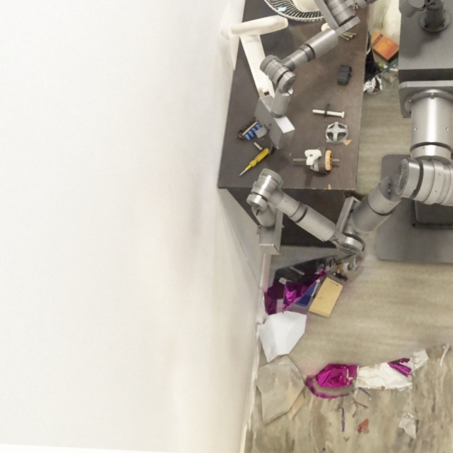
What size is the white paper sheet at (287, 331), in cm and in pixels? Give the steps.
Actual size ≈ 19.7 cm
Endpoints: (261, 341), (304, 326)
Size in pixels = √((304 − 261)² + (341 − 326)²) = 46 px
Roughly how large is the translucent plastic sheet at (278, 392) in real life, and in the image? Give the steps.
Actual size ≈ 20.0 cm
Endpoints: (265, 365), (287, 411)
Size in pixels = √((287 − 265)² + (411 − 365)²) = 51 px
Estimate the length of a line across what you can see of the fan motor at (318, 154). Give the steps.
Actual size ≈ 7.7 cm
Endpoints: (312, 168), (322, 147)
Size in pixels = √((322 − 312)² + (168 − 147)²) = 23 px
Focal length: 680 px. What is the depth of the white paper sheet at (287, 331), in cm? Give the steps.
Depth = focal length × actual size / size in pixels = 680 × 19.7 / 46 = 291.2 cm
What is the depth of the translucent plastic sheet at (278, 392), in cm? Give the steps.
Depth = focal length × actual size / size in pixels = 680 × 20.0 / 51 = 266.7 cm
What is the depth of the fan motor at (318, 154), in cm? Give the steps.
Depth = focal length × actual size / size in pixels = 680 × 7.7 / 23 = 227.7 cm
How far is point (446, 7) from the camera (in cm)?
167.8
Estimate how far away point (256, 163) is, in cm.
228.5
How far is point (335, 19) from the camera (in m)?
2.085
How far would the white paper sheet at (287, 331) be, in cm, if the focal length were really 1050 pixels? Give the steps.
Depth = focal length × actual size / size in pixels = 1050 × 19.7 / 46 = 449.7 cm
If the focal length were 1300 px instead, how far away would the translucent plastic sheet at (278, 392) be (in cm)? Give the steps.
Depth = focal length × actual size / size in pixels = 1300 × 20.0 / 51 = 509.8 cm
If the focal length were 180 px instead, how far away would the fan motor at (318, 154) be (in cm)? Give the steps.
Depth = focal length × actual size / size in pixels = 180 × 7.7 / 23 = 60.3 cm
